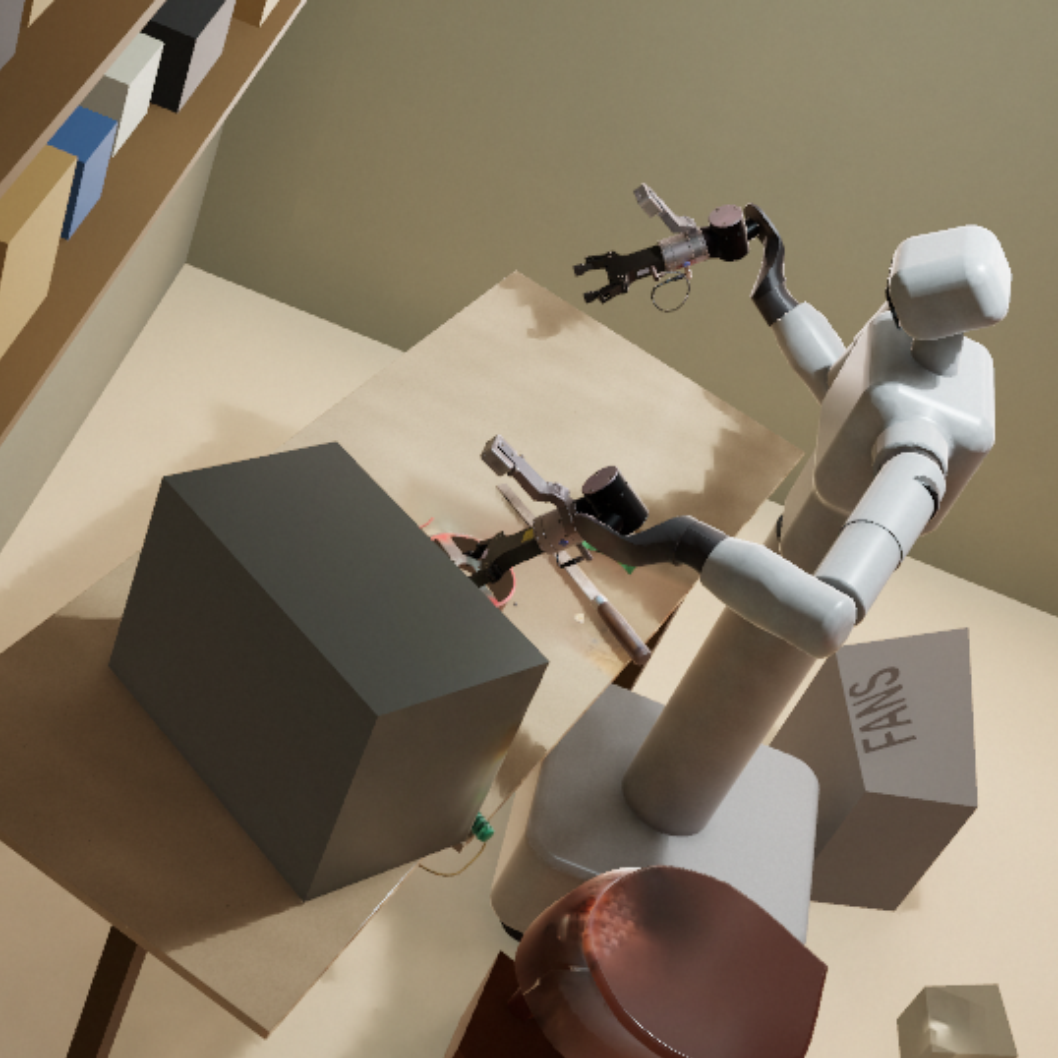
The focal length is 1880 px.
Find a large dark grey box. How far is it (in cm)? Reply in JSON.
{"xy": [356, 642], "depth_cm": 211.7}
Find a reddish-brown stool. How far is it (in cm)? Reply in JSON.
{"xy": [748, 1009], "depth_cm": 278.1}
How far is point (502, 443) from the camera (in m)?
2.51
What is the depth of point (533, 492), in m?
2.52
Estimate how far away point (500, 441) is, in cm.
251.0
